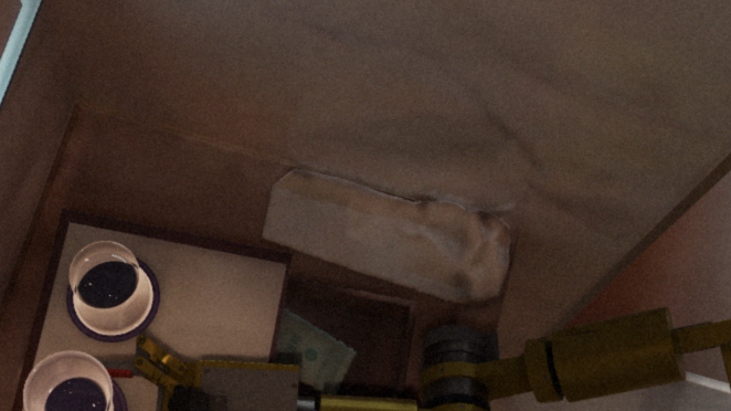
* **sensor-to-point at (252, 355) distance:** 120 cm.
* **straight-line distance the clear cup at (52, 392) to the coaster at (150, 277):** 15 cm.
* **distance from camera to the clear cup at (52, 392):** 113 cm.
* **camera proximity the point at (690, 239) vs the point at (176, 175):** The point at (176, 175).
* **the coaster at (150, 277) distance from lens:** 121 cm.
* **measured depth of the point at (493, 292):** 132 cm.
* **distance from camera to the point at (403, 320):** 131 cm.
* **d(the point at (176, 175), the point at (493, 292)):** 36 cm.
